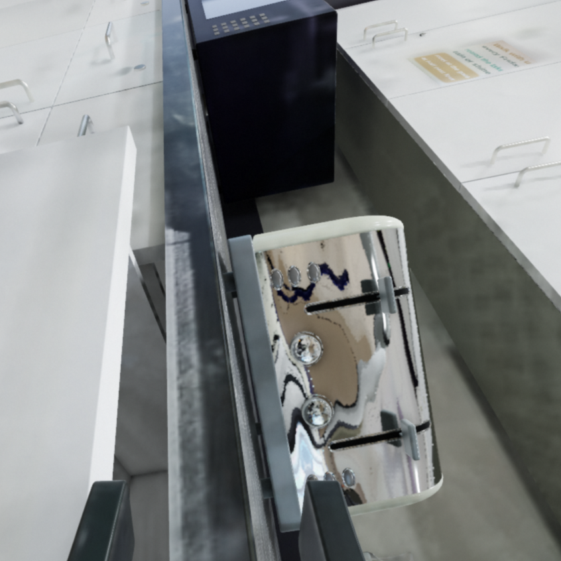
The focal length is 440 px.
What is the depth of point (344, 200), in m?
1.38
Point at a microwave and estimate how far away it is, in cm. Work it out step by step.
Location: (275, 35)
Endpoints: (204, 96), (336, 71)
Span in pixels = sqrt((336 - 204)^2 + (96 - 71)^2) = 134 px
True span: about 33.2 cm
Distance = focal length * true span / span in pixels = 440 * 33.2 / 134 = 109.0 cm
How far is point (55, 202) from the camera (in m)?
0.26
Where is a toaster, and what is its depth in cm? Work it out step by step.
Location: (330, 381)
Endpoints: (308, 224), (358, 515)
Span in pixels = sqrt((358 - 308)^2 + (515 - 224)^2) = 295 px
True span: about 25.8 cm
Distance = focal length * true span / span in pixels = 440 * 25.8 / 295 = 38.5 cm
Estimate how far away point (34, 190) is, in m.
0.27
